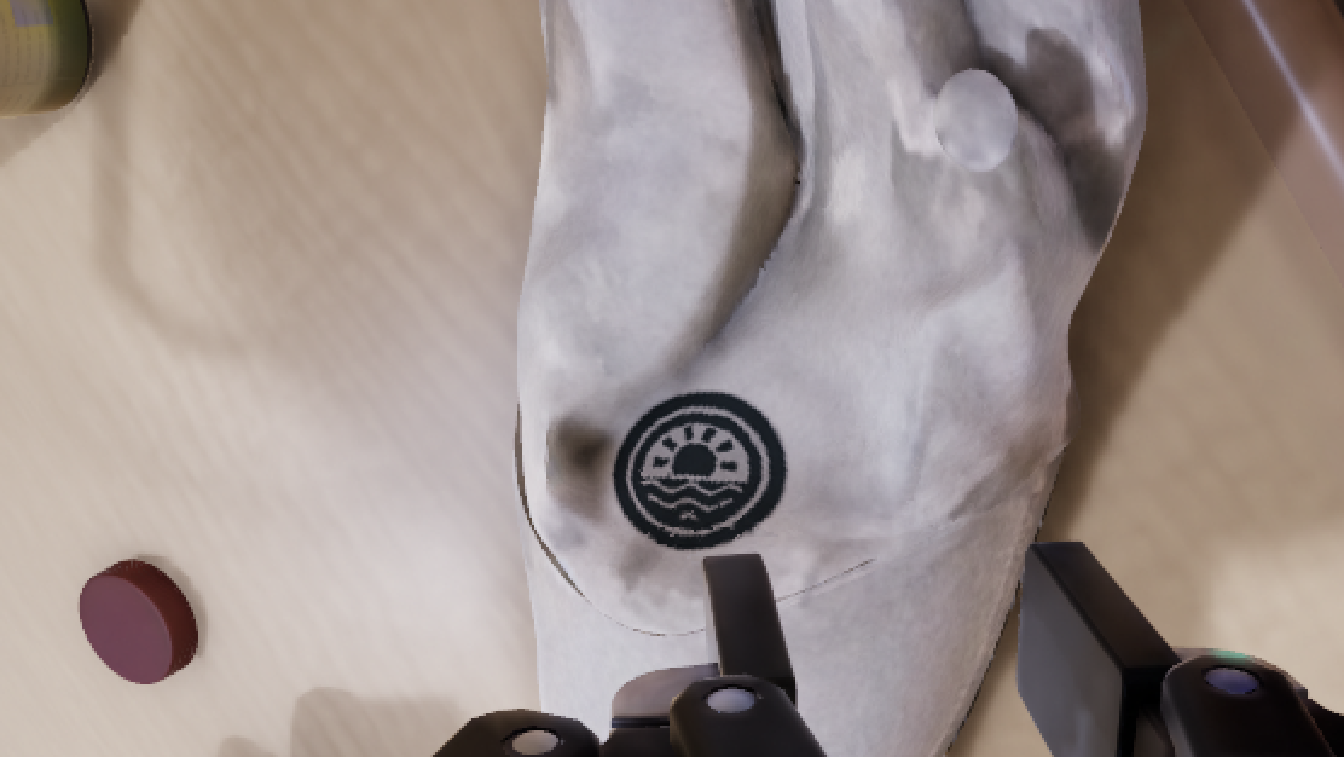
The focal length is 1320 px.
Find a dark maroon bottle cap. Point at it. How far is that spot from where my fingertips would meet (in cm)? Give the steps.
Where the fingertips would meet: at (887, 619), depth ≈ 17.1 cm
Dark maroon bottle cap: at (136, 613), depth ≈ 42.0 cm
Ahead = object depth − fingertip depth = 42.0 − 17.1 = 24.9 cm
Right of the fingertips ≈ -19.5 cm
Down from the fingertips ≈ 1.4 cm
Straight-line distance = √(ahead² + right² + down²) = √(24.9² + (-19.5)² + 1.4²) = 31.7 cm
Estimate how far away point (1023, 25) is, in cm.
21.6
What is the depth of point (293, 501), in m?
0.389
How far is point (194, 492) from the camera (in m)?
0.405
